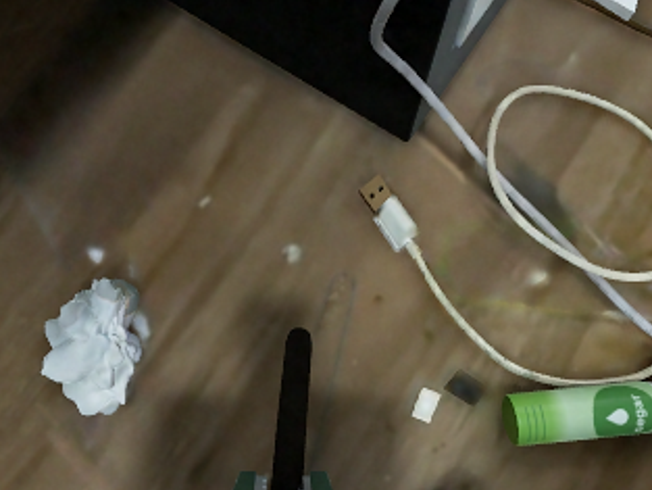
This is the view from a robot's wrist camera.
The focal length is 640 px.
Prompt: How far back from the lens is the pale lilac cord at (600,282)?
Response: 25 centimetres, roughly.

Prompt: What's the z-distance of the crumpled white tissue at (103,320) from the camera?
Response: About 24 centimetres from the camera.

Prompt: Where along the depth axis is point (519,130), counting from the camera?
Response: 29 centimetres, roughly.

